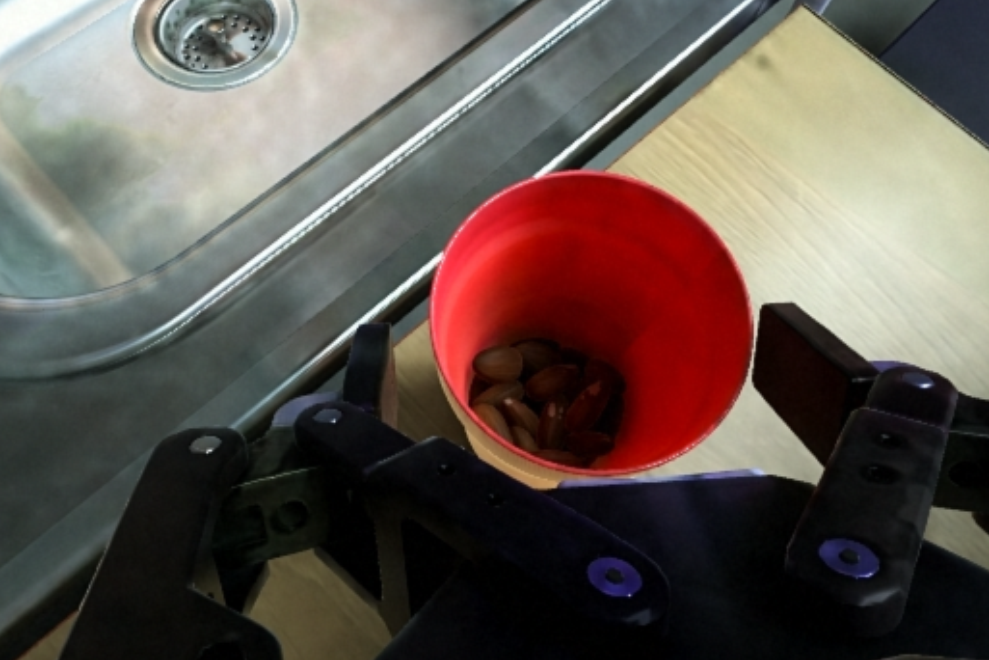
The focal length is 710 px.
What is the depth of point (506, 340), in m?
0.254
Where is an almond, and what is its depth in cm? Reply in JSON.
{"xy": [504, 367], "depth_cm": 23.7}
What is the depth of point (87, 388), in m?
0.264
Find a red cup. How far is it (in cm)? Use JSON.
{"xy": [523, 257], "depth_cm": 20.3}
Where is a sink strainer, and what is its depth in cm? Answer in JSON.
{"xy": [218, 24], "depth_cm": 51.1}
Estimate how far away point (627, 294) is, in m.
0.211
